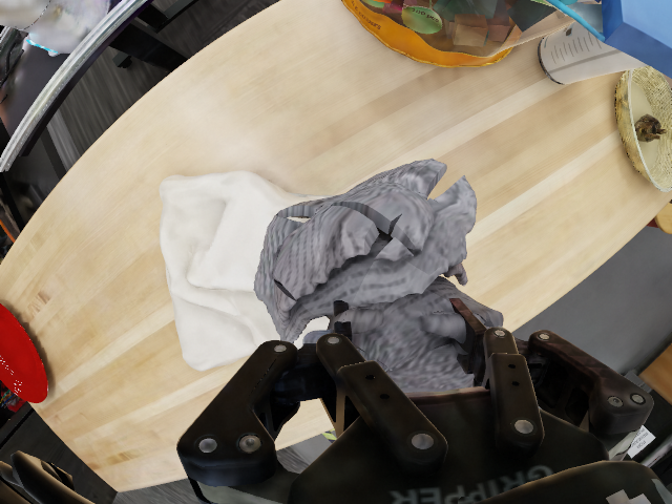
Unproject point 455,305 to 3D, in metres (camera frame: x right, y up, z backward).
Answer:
(0.056, -0.025, -0.149)

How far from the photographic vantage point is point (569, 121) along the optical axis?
1.288ft

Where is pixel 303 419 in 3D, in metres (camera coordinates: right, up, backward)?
(-0.054, -0.282, -0.512)

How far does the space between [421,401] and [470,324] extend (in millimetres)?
55

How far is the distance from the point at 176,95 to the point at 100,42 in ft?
0.845

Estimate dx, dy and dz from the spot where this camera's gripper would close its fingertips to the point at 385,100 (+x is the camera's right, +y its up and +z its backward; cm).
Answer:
(3.2, 22.1, -22.1)

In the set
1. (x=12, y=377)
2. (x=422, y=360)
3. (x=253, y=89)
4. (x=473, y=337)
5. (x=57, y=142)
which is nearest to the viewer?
(x=473, y=337)

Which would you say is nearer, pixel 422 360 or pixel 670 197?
pixel 422 360

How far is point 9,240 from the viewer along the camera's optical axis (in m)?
1.028

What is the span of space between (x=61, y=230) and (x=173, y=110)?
10.94 inches

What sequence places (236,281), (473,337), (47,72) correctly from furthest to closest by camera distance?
1. (47,72)
2. (236,281)
3. (473,337)

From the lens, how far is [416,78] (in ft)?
1.239

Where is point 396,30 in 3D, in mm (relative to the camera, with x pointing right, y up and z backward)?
(75, 273, -345)

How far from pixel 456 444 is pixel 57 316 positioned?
664 millimetres

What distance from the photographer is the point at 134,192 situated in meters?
0.403

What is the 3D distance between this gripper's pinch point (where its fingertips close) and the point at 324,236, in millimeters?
54

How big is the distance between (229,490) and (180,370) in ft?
1.630

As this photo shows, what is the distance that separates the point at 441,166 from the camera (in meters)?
0.213

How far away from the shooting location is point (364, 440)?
0.072 meters

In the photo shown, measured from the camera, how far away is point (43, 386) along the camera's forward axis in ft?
1.554

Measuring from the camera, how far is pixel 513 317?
47.4 cm

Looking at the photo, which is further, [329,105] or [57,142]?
[57,142]

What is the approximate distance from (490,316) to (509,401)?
67 mm

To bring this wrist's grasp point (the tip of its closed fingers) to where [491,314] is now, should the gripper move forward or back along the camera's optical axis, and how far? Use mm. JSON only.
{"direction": "back", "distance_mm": 29}

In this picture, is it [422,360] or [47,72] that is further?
[47,72]

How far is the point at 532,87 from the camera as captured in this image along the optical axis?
1.246ft

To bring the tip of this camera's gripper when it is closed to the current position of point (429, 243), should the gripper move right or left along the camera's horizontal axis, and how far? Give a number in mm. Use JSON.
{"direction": "right", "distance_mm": 21}
